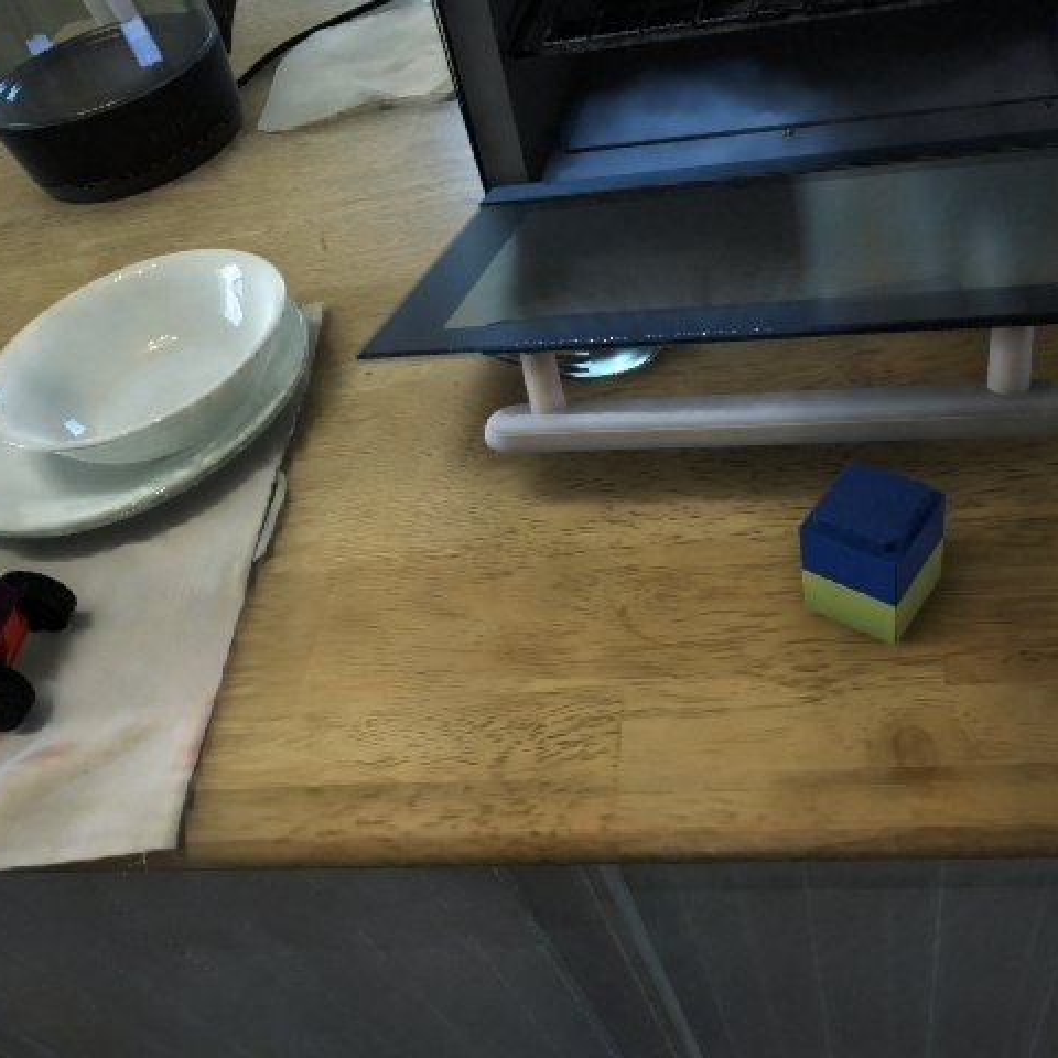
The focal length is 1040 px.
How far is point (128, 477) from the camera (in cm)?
44.0
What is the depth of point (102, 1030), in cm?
62.4
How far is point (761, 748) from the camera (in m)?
0.31
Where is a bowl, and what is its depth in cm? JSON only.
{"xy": [95, 400], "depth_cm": 47.8}
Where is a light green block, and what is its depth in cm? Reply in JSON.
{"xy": [884, 627], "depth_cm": 31.8}
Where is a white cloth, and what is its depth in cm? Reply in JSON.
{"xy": [336, 67], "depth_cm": 68.7}
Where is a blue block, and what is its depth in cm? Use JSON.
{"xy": [889, 527], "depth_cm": 29.8}
